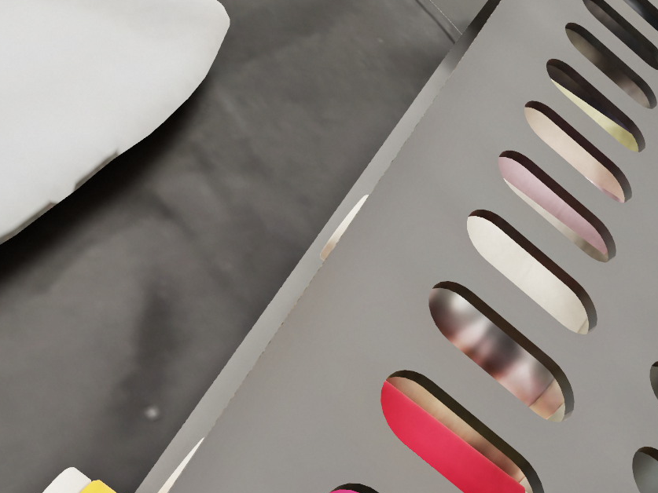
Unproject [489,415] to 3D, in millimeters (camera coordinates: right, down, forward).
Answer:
(20, 21, 117)

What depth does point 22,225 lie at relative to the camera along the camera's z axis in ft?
0.616

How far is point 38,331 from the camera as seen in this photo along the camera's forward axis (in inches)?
7.63

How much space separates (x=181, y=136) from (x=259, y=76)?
0.036 m

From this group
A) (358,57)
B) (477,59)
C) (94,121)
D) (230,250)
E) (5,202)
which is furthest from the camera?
(358,57)

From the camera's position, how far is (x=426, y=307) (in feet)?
0.401

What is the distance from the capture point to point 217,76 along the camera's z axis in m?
0.260

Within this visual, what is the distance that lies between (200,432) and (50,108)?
74mm

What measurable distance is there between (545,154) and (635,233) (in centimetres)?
2.0

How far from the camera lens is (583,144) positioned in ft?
0.559

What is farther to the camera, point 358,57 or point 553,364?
point 358,57

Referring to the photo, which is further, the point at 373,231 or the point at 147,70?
the point at 147,70

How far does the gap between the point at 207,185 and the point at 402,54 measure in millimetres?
94

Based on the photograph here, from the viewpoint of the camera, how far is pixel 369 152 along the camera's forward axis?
0.273m

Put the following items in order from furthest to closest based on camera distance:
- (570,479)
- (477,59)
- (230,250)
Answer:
(230,250) > (477,59) > (570,479)

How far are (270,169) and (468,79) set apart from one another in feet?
0.332

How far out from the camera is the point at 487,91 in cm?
16.0

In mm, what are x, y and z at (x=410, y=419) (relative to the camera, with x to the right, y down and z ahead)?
(16, 33, 184)

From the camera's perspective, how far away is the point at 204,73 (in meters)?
0.235

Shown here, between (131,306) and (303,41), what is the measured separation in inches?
4.34

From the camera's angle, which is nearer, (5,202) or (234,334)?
(5,202)

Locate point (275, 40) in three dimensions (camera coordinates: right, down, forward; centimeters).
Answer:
(-1.6, -6.0, 27.8)

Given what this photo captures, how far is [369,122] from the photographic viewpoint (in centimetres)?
28.0
